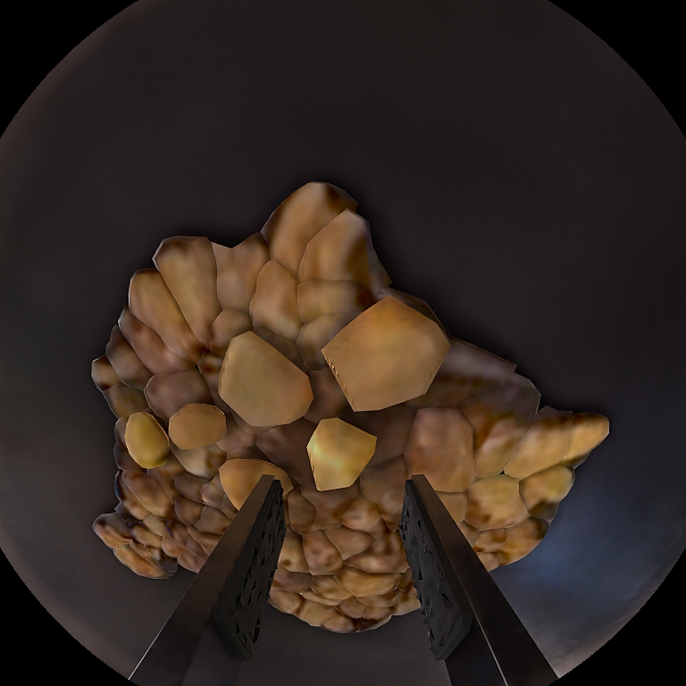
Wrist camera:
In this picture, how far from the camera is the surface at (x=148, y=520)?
13.1 cm
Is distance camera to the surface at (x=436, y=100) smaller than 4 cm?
no
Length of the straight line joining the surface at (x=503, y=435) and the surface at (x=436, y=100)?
13.8 cm
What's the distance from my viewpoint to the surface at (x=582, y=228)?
6.7 cm
